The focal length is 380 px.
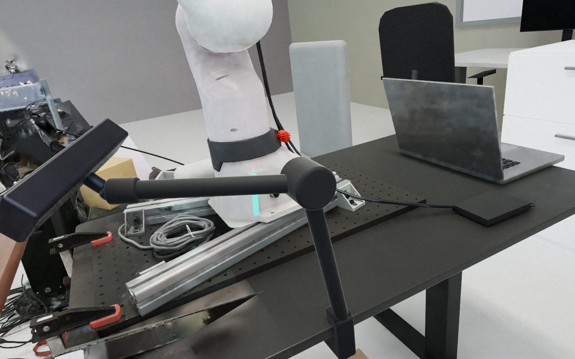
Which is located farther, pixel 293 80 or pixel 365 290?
pixel 293 80

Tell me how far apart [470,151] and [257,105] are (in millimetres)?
493

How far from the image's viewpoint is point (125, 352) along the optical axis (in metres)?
0.471

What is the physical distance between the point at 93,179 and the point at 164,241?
313 millimetres

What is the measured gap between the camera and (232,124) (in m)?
0.614

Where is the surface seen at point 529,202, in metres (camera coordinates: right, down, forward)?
(0.438, 0.042, 0.679)

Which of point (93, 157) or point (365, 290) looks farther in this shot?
point (365, 290)

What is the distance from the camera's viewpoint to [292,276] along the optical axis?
0.587 meters

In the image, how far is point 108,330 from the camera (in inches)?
20.18

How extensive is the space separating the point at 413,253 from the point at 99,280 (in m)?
0.516

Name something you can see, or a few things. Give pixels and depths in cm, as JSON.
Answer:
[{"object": "laptop", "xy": [421, 121], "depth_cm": 90.4}, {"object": "coiled grey cable", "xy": [178, 245], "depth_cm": 64.9}]

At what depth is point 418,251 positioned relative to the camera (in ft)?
1.991

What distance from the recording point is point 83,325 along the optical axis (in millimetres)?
509

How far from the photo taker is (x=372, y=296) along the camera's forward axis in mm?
522

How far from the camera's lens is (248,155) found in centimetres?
63.2

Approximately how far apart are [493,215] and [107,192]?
23.98 inches

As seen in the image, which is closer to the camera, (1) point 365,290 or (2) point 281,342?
(2) point 281,342

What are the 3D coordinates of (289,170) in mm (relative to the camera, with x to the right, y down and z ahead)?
(2, -9, 362)
